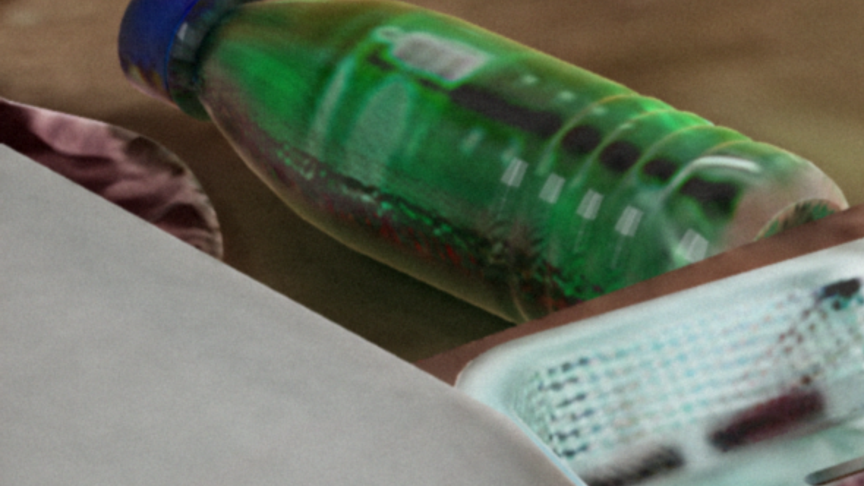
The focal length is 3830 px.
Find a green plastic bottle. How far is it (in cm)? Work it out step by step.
Position in the image: (298, 91)
Edge pixels: (443, 289), (539, 51)
Size in the image = √((539 - 443)² + (289 - 51)²) = 257 px
Real size ≈ 5.2 cm
Depth = focal length × real size / size in the image = 3830 × 5.2 / 257 = 77.5 cm
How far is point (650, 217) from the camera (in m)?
0.737
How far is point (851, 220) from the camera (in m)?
0.682
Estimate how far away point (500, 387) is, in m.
0.587
